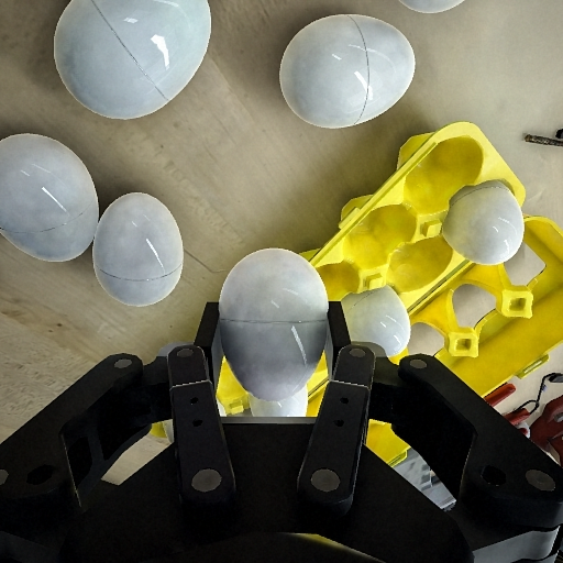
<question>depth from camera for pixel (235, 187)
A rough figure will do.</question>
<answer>25 cm</answer>
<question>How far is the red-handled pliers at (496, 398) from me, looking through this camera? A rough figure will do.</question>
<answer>52 cm</answer>
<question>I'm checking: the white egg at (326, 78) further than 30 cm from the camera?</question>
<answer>No</answer>
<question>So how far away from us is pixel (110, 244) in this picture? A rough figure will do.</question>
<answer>21 cm</answer>
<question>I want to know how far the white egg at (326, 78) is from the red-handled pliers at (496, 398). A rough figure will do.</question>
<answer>46 cm</answer>
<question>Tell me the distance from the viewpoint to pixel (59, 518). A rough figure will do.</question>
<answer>10 cm</answer>
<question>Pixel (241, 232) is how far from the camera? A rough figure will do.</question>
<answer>27 cm</answer>
